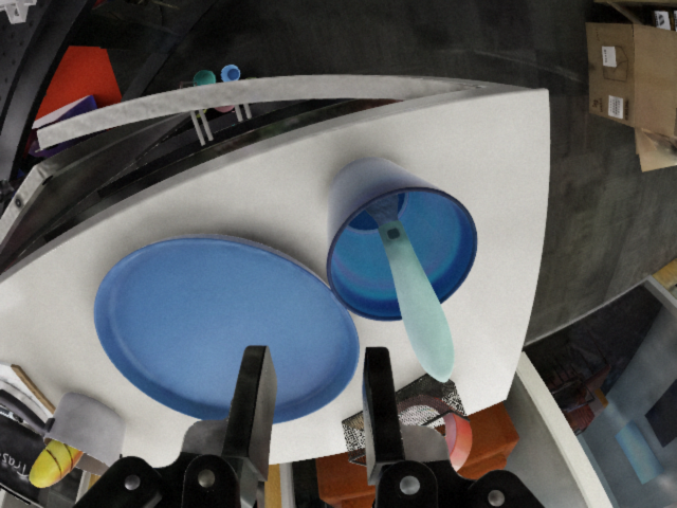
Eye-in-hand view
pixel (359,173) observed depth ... 6 inches
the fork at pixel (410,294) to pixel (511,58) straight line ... 58 inches
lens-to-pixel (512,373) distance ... 15 inches
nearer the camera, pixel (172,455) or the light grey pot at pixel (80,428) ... the light grey pot at pixel (80,428)
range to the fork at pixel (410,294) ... 6 inches
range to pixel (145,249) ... 7 inches
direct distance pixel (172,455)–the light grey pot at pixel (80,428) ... 8 inches
